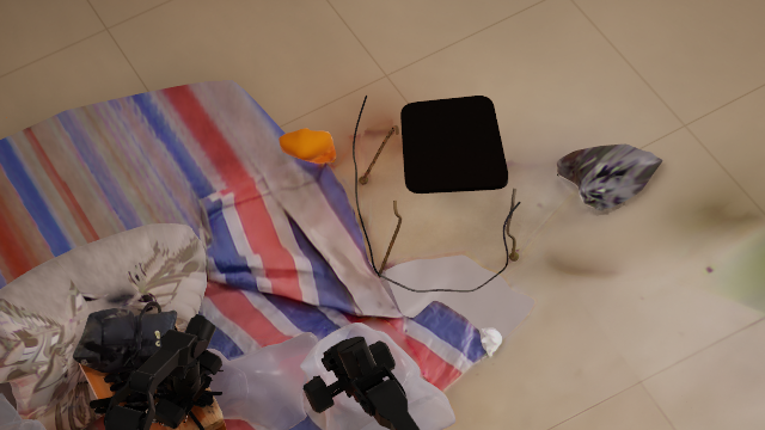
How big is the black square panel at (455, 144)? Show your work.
Physical size ≈ 24.6 cm
Endpoints: (402, 148), (501, 141)
Size in the image = √((501 - 402)² + (148 - 141)²) = 99 px
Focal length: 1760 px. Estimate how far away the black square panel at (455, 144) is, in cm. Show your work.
Distance from the camera = focal length × physical size / size in the image = 1760 × 24.6 / 99 = 437.3 cm
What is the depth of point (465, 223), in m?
4.571
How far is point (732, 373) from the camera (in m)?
4.268
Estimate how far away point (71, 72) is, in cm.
495.0
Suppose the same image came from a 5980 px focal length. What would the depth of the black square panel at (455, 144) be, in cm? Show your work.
Distance from the camera = focal length × physical size / size in the image = 5980 × 24.6 / 99 = 1485.9 cm
